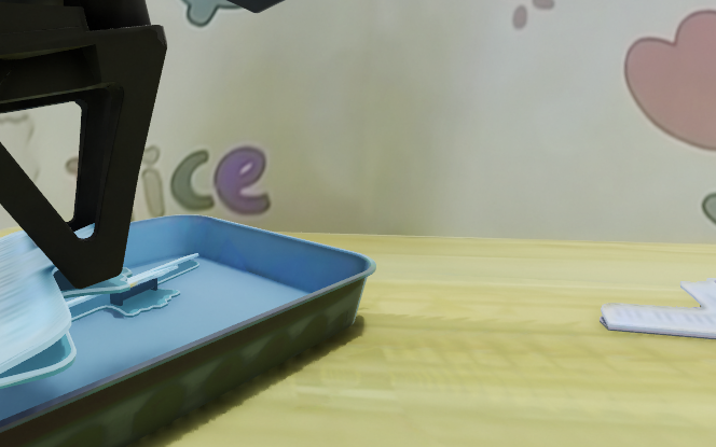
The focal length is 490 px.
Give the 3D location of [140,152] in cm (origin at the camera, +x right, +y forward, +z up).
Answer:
(-6.7, 14.1, 2.2)

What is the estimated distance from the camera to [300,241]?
0.312 m

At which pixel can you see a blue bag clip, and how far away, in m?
[149,296], 0.281 m

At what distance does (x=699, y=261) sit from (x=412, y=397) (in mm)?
342

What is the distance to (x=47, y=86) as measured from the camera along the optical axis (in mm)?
121

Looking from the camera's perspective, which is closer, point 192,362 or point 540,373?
point 192,362

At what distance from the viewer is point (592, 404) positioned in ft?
0.720

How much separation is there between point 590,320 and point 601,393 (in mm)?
84

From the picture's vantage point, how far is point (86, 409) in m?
0.143

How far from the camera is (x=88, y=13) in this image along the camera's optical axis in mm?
125

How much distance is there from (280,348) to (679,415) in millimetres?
159

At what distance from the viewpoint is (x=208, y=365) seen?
18.3 centimetres

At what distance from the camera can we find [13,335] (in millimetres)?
100

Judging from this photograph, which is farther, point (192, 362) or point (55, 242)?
point (192, 362)

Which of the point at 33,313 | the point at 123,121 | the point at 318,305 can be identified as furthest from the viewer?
the point at 318,305

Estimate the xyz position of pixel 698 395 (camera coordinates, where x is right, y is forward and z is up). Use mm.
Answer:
(139, 233, -71)

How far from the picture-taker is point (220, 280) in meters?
0.321

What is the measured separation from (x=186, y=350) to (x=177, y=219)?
0.219m
